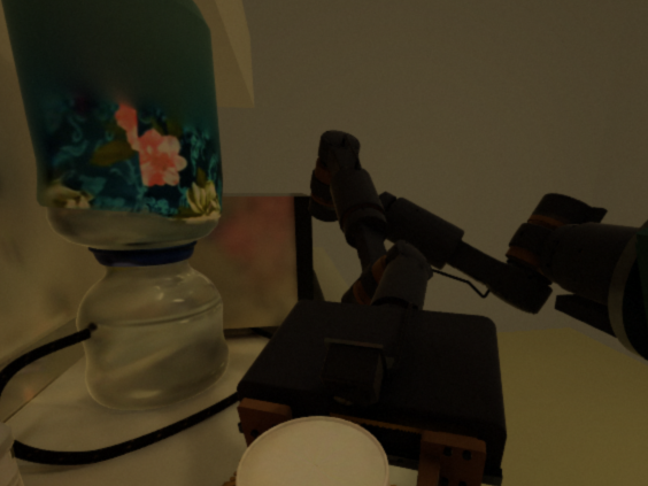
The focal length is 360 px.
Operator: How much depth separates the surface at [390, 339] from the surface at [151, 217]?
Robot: Around 344 millimetres
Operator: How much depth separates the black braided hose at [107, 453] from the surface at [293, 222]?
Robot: Around 384 millimetres
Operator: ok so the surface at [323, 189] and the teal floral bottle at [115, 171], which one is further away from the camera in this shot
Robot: The surface at [323, 189]
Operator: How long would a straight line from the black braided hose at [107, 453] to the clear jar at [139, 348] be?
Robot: Around 152 millimetres
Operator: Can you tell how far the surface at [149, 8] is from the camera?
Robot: Around 534 millimetres
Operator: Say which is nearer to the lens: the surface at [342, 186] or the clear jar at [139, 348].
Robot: The surface at [342, 186]
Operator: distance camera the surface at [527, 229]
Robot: Around 505 millimetres
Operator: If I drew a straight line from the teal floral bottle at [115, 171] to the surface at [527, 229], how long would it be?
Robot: Around 585 millimetres
